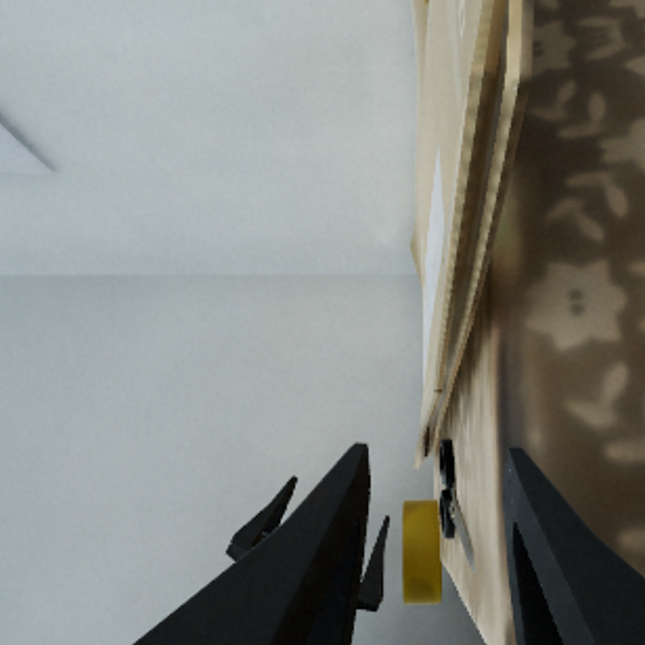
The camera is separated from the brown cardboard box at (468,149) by 3.5 inches.
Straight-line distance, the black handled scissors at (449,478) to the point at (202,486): 27.3 inches.
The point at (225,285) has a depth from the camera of 41.8 inches.
